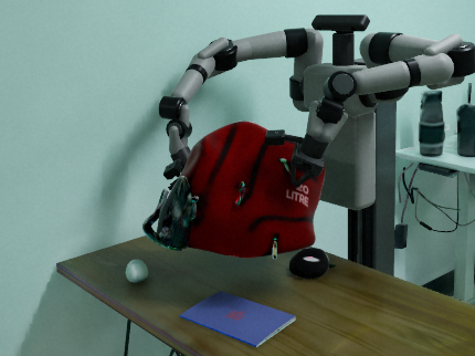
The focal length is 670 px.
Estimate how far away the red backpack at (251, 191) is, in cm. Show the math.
Actual size ≈ 35.6 cm
Opposite edges: (176, 180), (319, 201)
Apparent size = √((319 - 176)² + (201 - 180)²) = 145 px
Depth = focal length × actual size / apparent size = 670 × 35.6 / 145 = 164.5 cm
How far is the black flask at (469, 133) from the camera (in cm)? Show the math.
Actual size ≈ 20.1 cm
Opposite edges: (469, 104), (469, 156)
Apparent size = 156 - 104 = 52 px
Depth = focal length × actual size / apparent size = 670 × 20.1 / 52 = 259.0 cm
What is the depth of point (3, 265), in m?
1.79
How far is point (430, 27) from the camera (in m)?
2.77
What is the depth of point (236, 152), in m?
1.62
